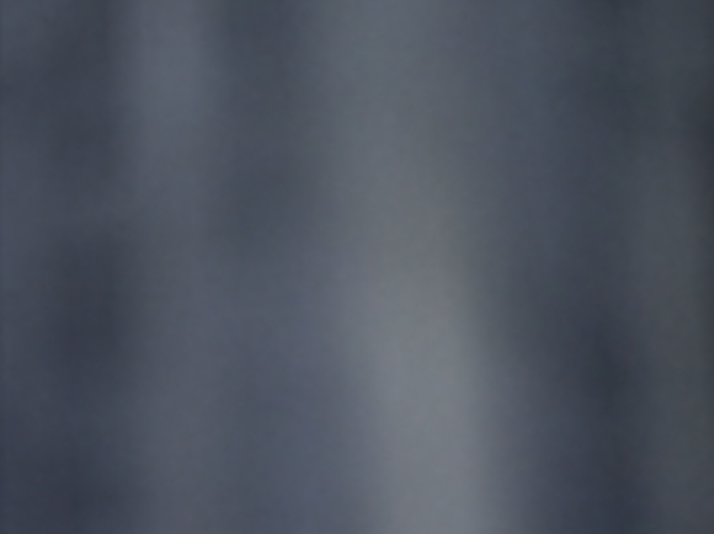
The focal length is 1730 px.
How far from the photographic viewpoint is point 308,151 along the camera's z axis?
6.0cm

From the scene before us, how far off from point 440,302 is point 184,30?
0.014m

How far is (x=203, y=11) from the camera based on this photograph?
0.204ft

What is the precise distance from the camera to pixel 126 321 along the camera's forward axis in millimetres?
61

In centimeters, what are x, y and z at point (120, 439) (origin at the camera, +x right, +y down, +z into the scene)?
(-0.8, 0.6, 6.0)

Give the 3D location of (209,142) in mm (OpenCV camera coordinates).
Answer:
(-5, -4, 61)

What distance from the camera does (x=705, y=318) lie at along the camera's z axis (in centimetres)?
6.1

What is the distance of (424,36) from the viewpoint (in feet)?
0.199

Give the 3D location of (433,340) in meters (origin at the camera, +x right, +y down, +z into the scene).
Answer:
(0.003, 0.002, 0.058)

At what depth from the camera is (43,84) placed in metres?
0.065

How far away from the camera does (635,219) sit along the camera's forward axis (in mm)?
61

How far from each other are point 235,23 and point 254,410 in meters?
0.014

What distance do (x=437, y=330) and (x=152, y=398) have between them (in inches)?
0.40

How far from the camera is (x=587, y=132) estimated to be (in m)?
0.061

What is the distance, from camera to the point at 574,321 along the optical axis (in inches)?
2.32
